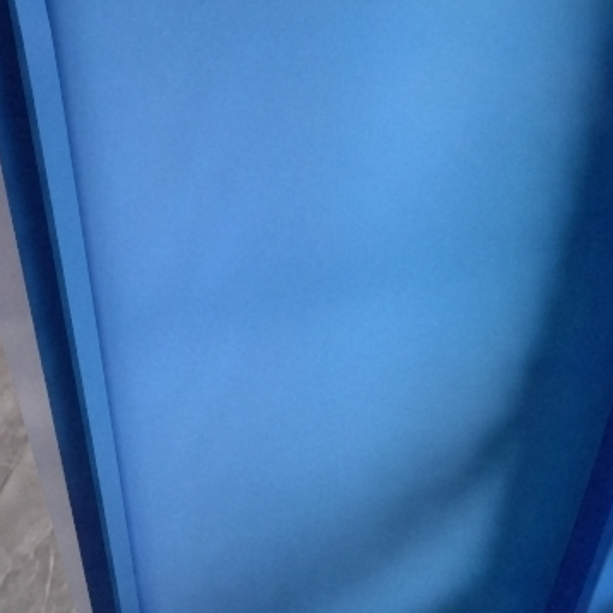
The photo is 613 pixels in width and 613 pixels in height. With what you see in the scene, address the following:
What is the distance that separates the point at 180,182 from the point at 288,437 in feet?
0.095

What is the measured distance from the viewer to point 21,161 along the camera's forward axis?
6.1 cm

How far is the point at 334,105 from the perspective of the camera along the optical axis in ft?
0.223

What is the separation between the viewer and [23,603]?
1.065 feet

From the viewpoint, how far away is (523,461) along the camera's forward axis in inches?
4.05

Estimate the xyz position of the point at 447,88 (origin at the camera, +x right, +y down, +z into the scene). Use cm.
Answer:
(1.0, -1.6, 7.1)

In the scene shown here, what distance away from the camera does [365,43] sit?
67 millimetres

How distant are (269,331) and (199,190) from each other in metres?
0.015

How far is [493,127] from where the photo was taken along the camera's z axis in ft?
0.248

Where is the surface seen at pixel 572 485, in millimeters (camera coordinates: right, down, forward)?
(31, 21, 110)

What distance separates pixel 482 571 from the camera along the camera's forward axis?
11.3 centimetres

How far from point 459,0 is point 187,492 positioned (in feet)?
0.153

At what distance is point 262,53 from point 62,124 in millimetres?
15

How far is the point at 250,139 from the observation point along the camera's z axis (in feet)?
0.218

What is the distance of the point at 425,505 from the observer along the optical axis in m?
0.100

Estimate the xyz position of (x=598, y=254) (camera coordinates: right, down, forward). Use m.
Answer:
(0.027, -0.005, 0.089)
